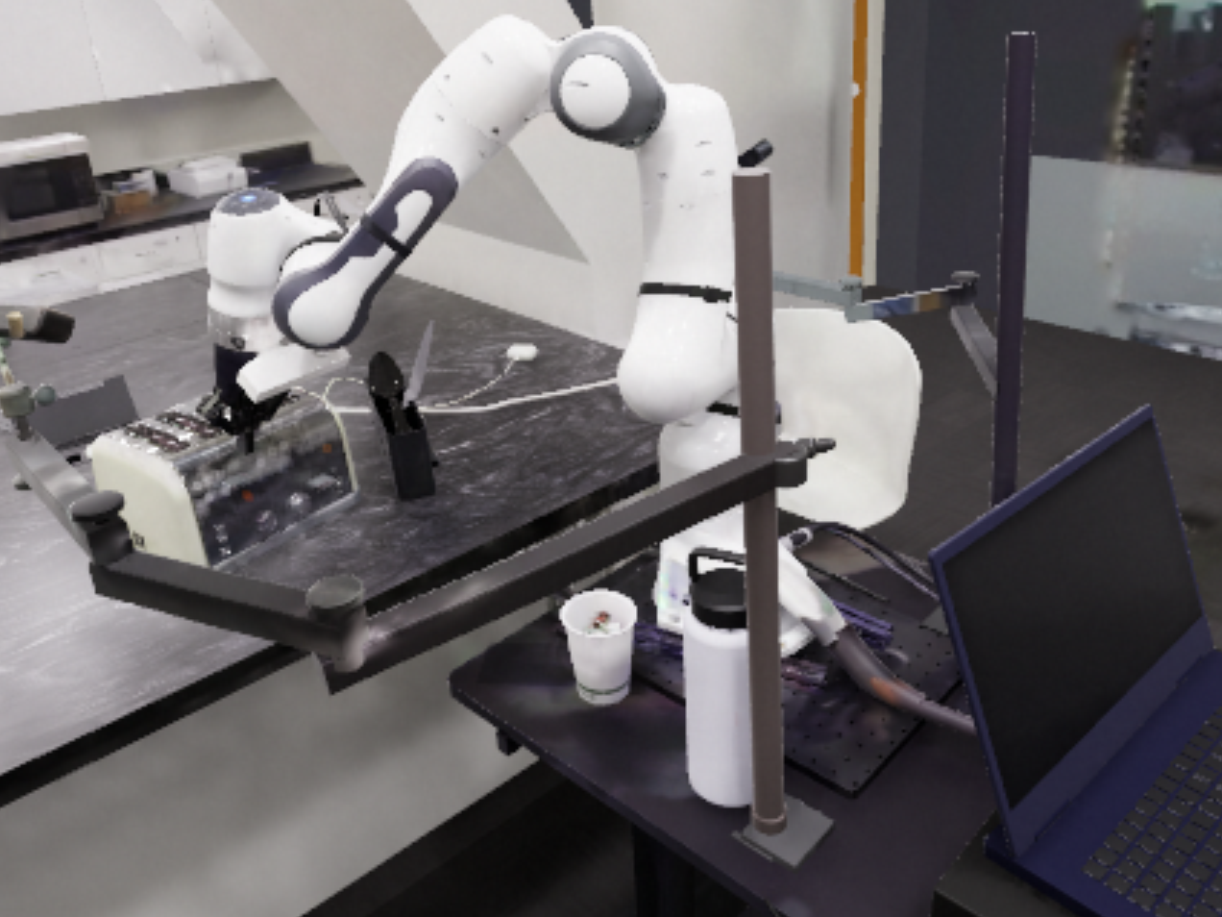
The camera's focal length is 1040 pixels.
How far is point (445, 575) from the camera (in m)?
1.388
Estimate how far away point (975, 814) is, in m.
1.045
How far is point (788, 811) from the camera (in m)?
1.049
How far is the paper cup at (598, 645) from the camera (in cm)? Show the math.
Physical size: about 12.8 cm
Opposite edges: (598, 591), (598, 702)
Apparent size = 702 - 591 = 111 px
Depth = focal length * physical size / apparent size = 1040 * 12.8 / 111 = 119.9 cm
